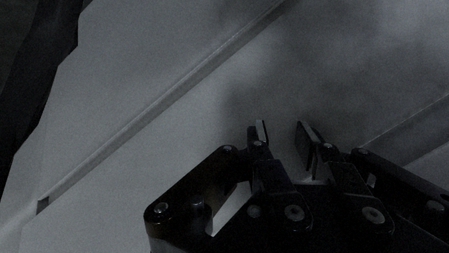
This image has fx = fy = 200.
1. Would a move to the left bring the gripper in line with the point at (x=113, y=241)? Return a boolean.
True
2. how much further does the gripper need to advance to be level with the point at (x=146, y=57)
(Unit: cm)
Approximately 21.4 cm
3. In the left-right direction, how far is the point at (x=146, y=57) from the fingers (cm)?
Left: 20.0 cm
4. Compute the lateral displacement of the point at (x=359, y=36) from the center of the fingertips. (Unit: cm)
Right: 7.1 cm
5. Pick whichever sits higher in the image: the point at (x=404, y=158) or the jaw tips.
The jaw tips
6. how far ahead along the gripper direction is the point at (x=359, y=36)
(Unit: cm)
Approximately 3.8 cm
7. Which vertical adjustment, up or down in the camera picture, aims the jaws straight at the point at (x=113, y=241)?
Down
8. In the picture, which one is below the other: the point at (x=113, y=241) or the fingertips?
The point at (x=113, y=241)
